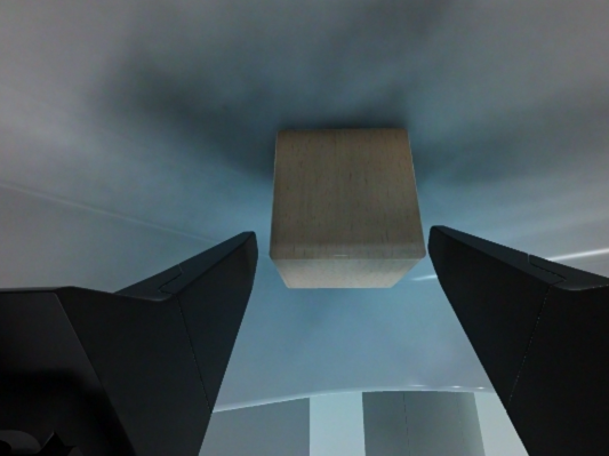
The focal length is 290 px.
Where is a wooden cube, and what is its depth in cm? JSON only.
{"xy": [361, 198], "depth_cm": 8.9}
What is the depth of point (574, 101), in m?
0.09
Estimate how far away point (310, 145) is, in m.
0.10
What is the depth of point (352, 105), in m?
0.09
